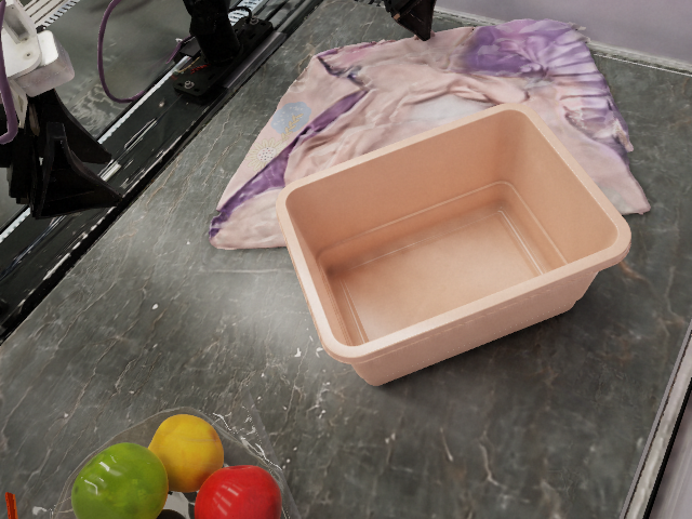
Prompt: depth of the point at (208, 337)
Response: 68.0 cm.

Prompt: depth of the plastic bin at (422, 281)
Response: 67.0 cm.

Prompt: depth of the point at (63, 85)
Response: 99.7 cm.

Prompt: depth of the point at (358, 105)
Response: 84.8 cm.

